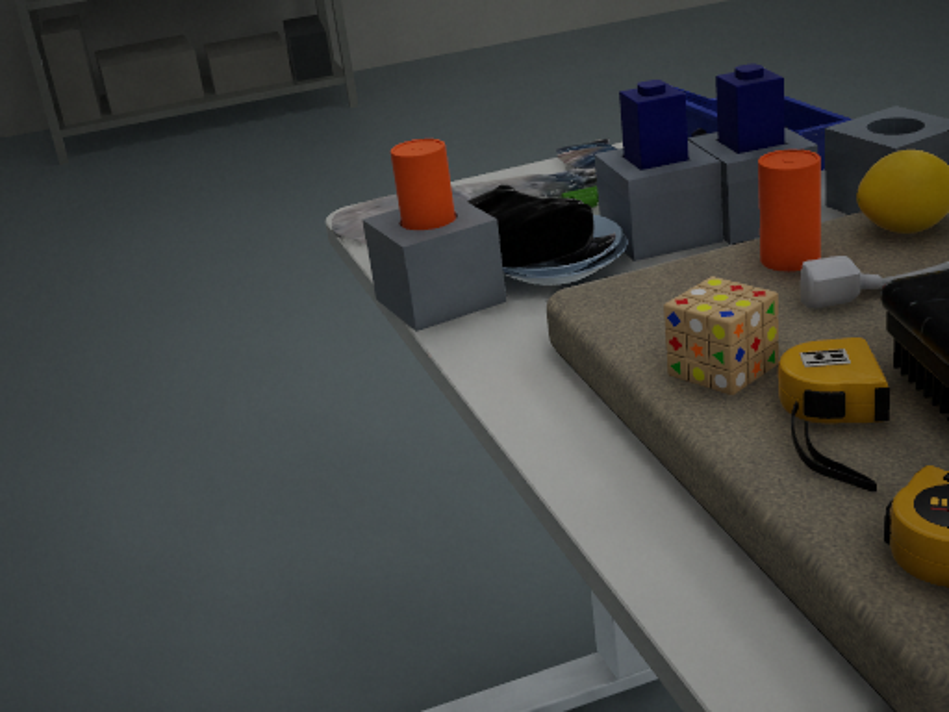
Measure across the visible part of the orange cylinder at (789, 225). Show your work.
Physical size ≈ 9.6 cm
Opposite edges: (789, 150), (789, 270)
Size in the image = 270 - 150 = 120 px
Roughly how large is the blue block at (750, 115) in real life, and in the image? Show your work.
Physical size ≈ 8.0 cm
Opposite edges: (749, 64), (751, 151)
Size in the image = sqrt((751 - 749)^2 + (151 - 64)^2) = 87 px
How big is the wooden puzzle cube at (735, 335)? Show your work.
Physical size ≈ 7.7 cm
Opposite edges: (665, 335), (778, 335)
Size in the image = 778 - 665 = 113 px
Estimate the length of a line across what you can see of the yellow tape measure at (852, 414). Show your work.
Physical size ≈ 6.0 cm
Opposite edges: (791, 414), (889, 414)
Size in the image = 889 - 791 = 98 px
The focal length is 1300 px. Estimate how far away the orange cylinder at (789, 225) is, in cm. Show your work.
Depth = focal length * physical size / size in the image = 1300 * 9.6 / 120 = 104.0 cm
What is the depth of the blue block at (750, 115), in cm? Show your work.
Depth = focal length * physical size / size in the image = 1300 * 8.0 / 87 = 119.5 cm
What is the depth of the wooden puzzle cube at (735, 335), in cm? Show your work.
Depth = focal length * physical size / size in the image = 1300 * 7.7 / 113 = 88.6 cm
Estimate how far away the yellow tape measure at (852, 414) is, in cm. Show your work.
Depth = focal length * physical size / size in the image = 1300 * 6.0 / 98 = 79.6 cm
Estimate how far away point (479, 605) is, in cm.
196.1
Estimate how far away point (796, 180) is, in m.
1.016
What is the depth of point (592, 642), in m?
1.853
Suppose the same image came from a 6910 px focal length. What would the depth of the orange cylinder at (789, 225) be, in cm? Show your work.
Depth = focal length * physical size / size in the image = 6910 * 9.6 / 120 = 552.8 cm
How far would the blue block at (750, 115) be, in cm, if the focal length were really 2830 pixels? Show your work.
Depth = focal length * physical size / size in the image = 2830 * 8.0 / 87 = 260.2 cm
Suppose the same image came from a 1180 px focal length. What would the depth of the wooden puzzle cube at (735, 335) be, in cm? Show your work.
Depth = focal length * physical size / size in the image = 1180 * 7.7 / 113 = 80.4 cm
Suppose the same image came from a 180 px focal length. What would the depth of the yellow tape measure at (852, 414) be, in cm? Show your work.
Depth = focal length * physical size / size in the image = 180 * 6.0 / 98 = 11.0 cm
